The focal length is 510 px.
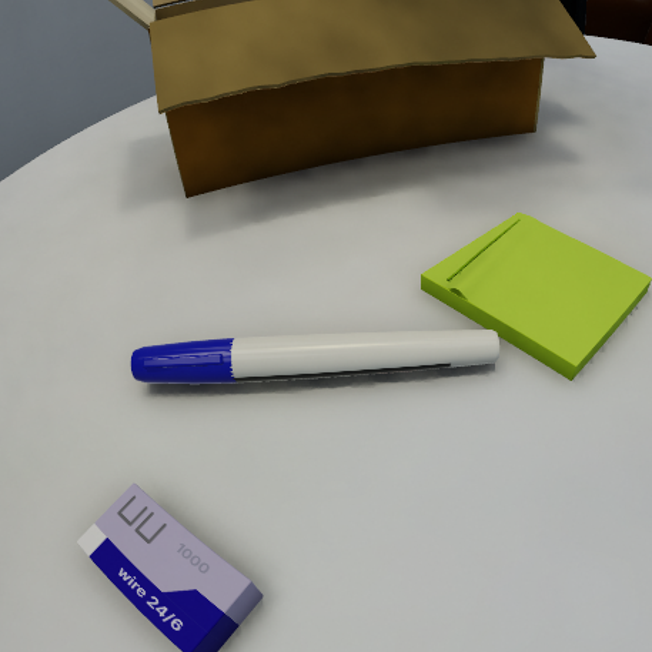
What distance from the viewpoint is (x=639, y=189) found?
272mm

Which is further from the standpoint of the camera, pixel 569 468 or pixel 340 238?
pixel 340 238

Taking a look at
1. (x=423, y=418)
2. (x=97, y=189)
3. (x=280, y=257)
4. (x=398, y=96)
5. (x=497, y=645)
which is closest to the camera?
(x=497, y=645)

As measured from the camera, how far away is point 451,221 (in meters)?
0.257

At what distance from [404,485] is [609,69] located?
0.586m

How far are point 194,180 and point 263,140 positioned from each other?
0.049 meters

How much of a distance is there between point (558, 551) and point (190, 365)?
5.35 inches

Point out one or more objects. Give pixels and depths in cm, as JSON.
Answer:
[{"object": "small staple box", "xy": [170, 584], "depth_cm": 12.2}, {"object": "brown cardboard box", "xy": [230, 119], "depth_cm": 28.4}, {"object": "white marker", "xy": [381, 345], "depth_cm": 17.6}]

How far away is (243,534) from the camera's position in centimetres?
14.6

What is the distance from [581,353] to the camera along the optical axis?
17.0 cm

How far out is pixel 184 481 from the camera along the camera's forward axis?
0.162m

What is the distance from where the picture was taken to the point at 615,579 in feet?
0.382

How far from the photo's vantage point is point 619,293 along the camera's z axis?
19.1 centimetres

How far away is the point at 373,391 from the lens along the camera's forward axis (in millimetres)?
181

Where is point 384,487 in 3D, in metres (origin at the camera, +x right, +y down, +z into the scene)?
(0.017, 0.050, 0.152)

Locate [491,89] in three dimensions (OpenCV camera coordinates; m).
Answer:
(0.108, -0.163, 0.311)

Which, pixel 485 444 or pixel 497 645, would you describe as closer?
pixel 497 645
